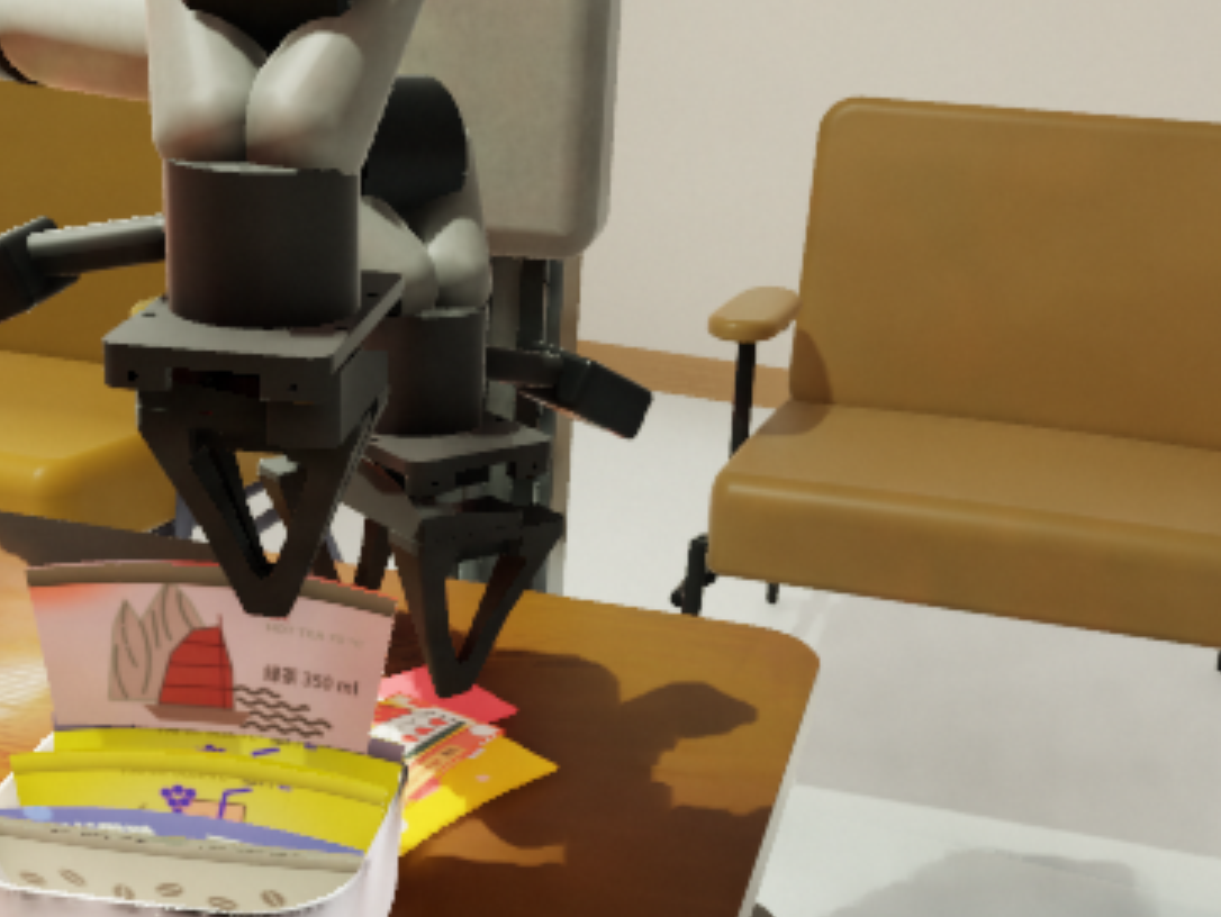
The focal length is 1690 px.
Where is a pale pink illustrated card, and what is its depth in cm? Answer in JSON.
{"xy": [204, 642], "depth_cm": 54.4}
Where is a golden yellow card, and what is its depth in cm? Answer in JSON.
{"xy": [450, 804], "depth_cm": 64.2}
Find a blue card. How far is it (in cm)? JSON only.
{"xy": [106, 820], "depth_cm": 51.6}
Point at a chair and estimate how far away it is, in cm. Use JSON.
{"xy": [1118, 426], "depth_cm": 207.6}
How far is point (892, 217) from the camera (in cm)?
213.9
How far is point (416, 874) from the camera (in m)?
0.601
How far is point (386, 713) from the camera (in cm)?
70.7
